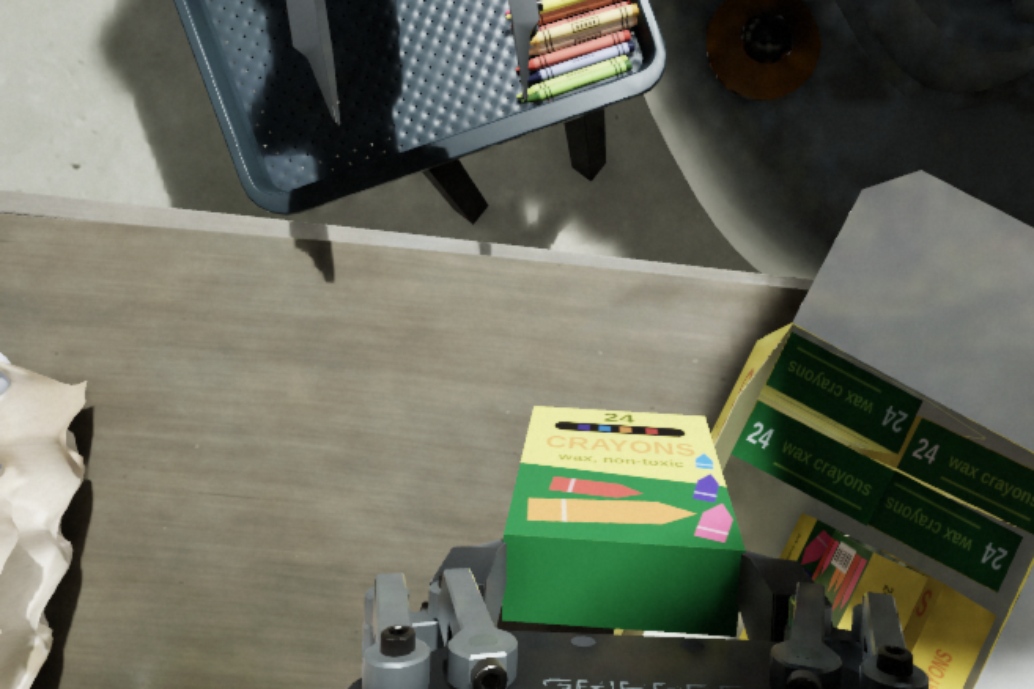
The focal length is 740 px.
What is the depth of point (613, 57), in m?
0.54
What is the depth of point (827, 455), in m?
0.33
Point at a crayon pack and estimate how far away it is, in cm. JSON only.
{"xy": [622, 537], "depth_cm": 20.9}
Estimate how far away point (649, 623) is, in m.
0.21
